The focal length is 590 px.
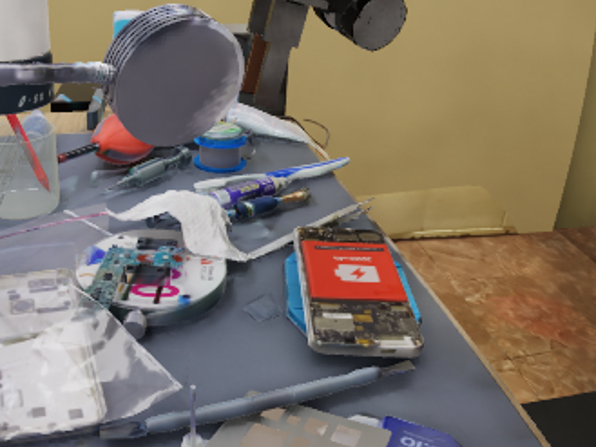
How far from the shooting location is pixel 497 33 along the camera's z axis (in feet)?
6.087

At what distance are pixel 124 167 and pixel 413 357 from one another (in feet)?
1.226

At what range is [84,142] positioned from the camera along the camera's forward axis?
2.148ft

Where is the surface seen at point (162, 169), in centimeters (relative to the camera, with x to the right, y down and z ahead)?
(-13.3, -5.4, 56.4)

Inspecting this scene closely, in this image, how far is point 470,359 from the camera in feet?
1.198

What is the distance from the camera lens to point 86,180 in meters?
0.556

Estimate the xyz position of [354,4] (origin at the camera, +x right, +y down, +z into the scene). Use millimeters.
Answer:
(66, -231, 598)

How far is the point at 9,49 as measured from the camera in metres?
0.297

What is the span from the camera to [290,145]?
70.0 cm

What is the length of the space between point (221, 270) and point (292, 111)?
4.744ft

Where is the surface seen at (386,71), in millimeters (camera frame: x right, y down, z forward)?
(292, -474, 1816)

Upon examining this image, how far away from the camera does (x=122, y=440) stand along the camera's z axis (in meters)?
0.273

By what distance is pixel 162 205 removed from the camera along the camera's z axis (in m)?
0.418

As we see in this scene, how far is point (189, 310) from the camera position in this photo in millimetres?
367
